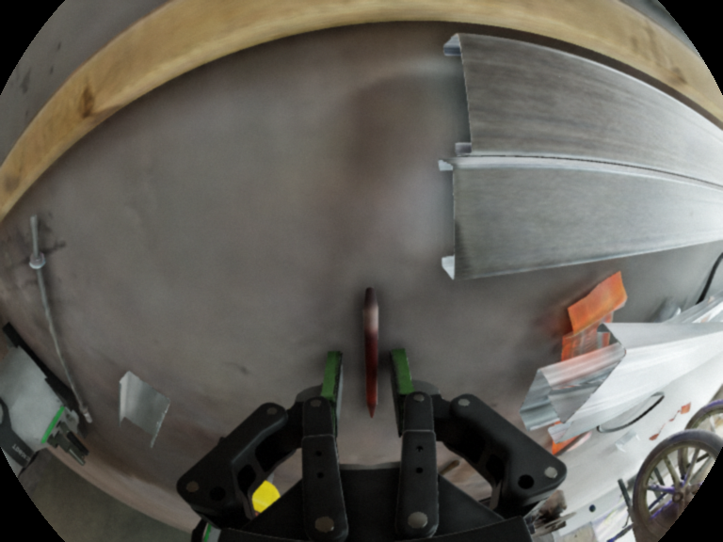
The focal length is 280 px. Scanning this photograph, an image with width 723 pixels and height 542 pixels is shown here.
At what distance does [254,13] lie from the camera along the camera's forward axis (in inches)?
2.38

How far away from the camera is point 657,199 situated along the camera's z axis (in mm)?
87

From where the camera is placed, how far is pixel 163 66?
67mm

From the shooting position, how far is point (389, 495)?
0.067 metres

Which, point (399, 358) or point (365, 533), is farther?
point (399, 358)

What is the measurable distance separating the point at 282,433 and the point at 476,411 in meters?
0.080

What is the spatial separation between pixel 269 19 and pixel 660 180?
200mm

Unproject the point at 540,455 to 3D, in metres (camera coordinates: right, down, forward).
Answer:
(0.062, 0.064, 0.067)

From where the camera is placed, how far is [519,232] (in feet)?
0.324

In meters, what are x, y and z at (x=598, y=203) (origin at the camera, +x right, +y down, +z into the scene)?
(0.108, -0.031, 0.091)

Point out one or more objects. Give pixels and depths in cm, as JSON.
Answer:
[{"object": "red pencil", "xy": [369, 374], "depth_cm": 14.9}, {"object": "silver metal profile", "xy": [646, 352], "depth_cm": 6.8}, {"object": "short silver profile offcut", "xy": [134, 402], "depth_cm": 19.0}]

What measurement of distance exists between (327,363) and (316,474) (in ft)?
0.231

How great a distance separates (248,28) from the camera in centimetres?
6.4

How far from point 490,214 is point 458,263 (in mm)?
23

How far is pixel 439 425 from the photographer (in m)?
0.101

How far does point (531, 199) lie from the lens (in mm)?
92

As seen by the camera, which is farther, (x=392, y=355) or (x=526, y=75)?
(x=392, y=355)
